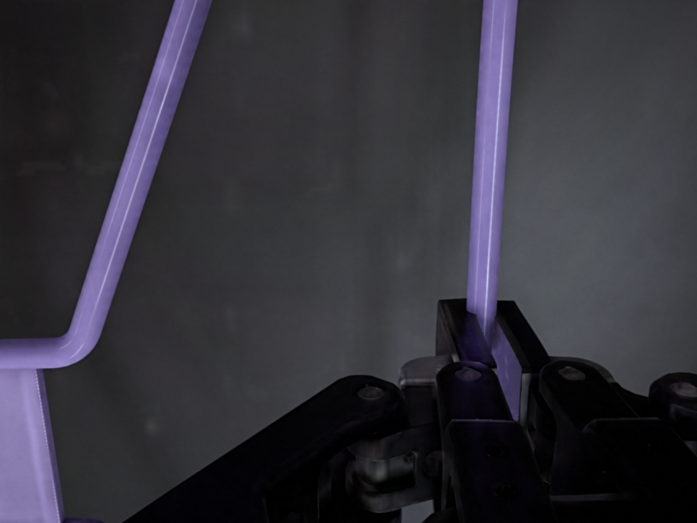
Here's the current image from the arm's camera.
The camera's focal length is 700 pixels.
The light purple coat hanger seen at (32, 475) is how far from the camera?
About 16.9 cm.
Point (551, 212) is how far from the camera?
About 21.9 cm.
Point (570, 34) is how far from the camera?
About 20.2 cm.
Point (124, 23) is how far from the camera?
About 19.6 cm.
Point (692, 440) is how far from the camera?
About 12.0 cm.
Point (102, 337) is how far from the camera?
About 22.8 cm.
